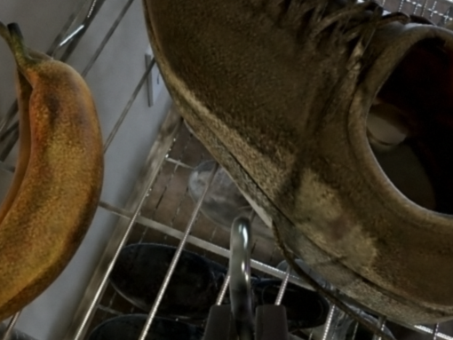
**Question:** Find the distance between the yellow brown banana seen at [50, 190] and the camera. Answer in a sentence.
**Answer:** The scene depth at the yellow brown banana seen at [50, 190] is 21.7 centimeters.

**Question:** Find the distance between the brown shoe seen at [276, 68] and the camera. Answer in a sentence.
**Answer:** The scene depth at the brown shoe seen at [276, 68] is 24.0 centimeters.

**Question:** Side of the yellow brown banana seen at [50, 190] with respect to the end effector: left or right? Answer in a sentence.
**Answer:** The side of the gripper that the yellow brown banana seen at [50, 190] is on is the left.

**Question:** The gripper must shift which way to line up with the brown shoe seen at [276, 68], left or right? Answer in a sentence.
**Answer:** The brown shoe seen at [276, 68] is positioned to the gripper's right.

